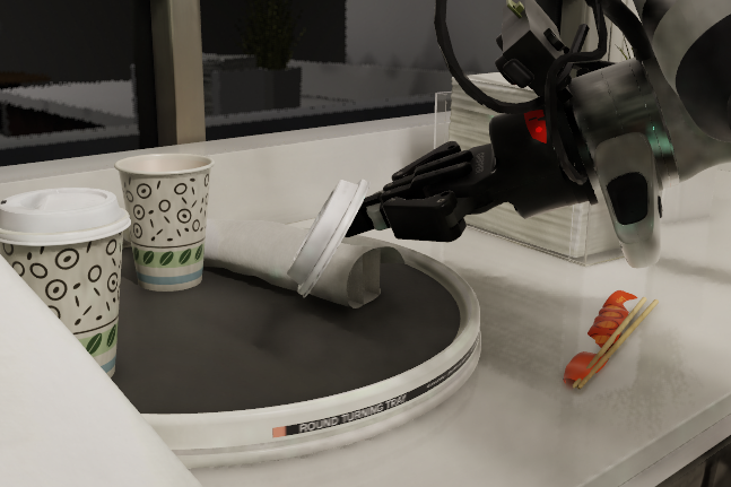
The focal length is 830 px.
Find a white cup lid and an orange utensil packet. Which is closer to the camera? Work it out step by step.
White cup lid: pixel (320, 237), depth ≈ 53.7 cm
Orange utensil packet: pixel (599, 332), depth ≈ 70.3 cm
Depths: 53.7 < 70.3
Closer: white cup lid
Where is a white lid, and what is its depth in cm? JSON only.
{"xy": [55, 214], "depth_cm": 51.7}
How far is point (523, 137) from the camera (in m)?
0.539
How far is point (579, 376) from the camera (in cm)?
61.5
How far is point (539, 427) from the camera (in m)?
0.551
